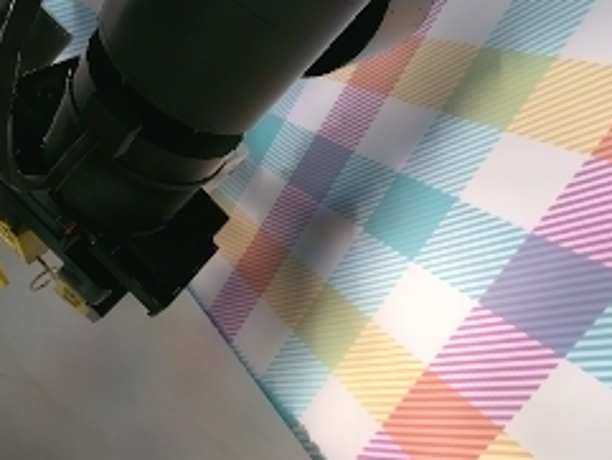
(1) Which is closer to where the photo was taken from, pixel (59,49) or pixel (590,440)?
Solution: Pixel (59,49) is the nearer one.
(2) How far does pixel (534,207) sit from pixel (59,49)?
Solution: That's roughly 48 centimetres.
(3) Pixel (79,245) closer than pixel (336,189)? (yes/no)
Solution: yes
(4) Estimate how far from the lens pixel (534,207) is.
Solution: 53 centimetres, roughly.
(5) I want to know how far pixel (79,245) is from pixel (336,189).
Solution: 56 centimetres
(6) In this picture, how far from the camera is pixel (460,72)?
Solution: About 63 centimetres from the camera.
(7) At what distance from the camera does pixel (496,217) appear?
Solution: Maybe 55 centimetres.
